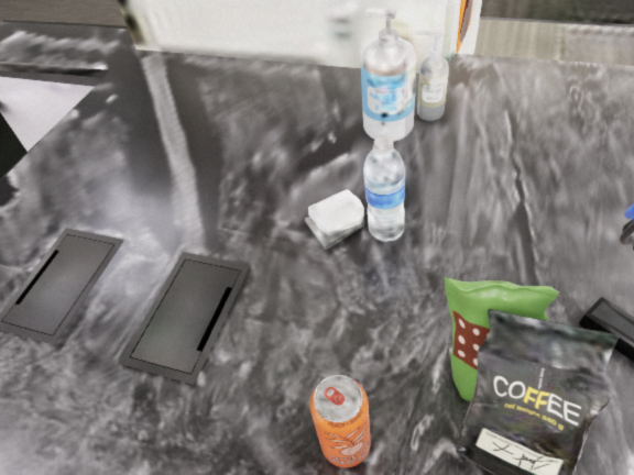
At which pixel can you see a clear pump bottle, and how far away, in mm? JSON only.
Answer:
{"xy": [378, 76], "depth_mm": 954}

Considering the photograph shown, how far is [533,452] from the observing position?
59.7 cm

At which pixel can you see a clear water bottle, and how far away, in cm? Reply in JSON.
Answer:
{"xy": [390, 177], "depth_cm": 78.9}

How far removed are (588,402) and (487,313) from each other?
139 millimetres

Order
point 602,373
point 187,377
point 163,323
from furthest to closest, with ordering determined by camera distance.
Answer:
point 163,323 → point 187,377 → point 602,373

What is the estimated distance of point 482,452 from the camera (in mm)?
636

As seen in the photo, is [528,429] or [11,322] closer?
[528,429]

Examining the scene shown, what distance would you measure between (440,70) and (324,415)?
2.328ft

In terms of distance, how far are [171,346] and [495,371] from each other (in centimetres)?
48.6

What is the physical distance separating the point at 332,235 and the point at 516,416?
431 mm

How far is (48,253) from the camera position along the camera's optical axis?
97.4cm

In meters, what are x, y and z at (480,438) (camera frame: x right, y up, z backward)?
(0.194, -0.239, -0.629)

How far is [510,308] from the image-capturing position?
616 millimetres

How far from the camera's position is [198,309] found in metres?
0.863

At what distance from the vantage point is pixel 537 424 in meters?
0.586

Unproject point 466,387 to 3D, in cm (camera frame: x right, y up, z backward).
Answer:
(20.0, -20.1, -70.9)

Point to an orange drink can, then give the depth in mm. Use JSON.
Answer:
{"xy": [334, 408], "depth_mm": 582}

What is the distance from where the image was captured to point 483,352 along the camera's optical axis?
62.5cm

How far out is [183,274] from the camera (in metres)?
0.912

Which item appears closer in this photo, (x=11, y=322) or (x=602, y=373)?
(x=602, y=373)

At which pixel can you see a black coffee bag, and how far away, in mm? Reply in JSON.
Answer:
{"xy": [554, 362], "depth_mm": 601}
